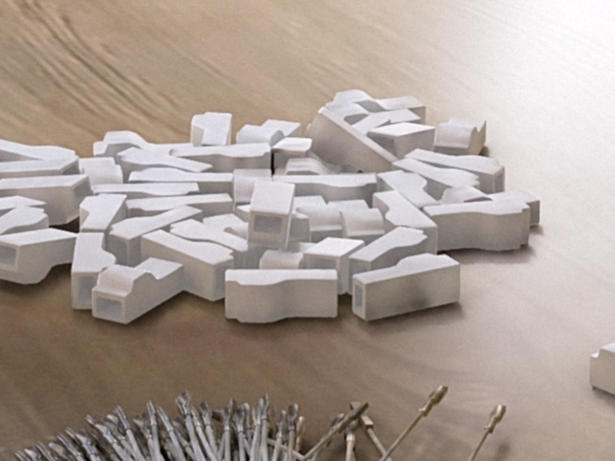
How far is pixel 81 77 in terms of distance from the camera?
1.014m

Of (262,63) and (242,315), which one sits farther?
(262,63)

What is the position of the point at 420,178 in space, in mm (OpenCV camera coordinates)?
(29, -13, 901)

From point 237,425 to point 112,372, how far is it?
5.7cm

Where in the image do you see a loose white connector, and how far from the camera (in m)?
[262, 230], 0.850 m

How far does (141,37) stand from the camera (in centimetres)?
105.3

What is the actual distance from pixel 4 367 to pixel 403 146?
167 millimetres

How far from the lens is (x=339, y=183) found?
89.7 centimetres

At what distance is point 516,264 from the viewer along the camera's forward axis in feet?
2.863

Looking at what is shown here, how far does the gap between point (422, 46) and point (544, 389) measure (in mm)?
268

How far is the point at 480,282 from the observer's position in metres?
0.861

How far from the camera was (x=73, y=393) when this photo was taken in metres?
0.791

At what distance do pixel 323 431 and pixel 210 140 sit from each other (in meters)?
0.174

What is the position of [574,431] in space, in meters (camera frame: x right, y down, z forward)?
(0.059, 0.045, 0.773)

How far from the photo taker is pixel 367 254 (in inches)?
33.36

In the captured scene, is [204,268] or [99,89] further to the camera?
[99,89]

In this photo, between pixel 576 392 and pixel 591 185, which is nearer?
pixel 576 392

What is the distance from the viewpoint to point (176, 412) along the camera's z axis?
78.1cm
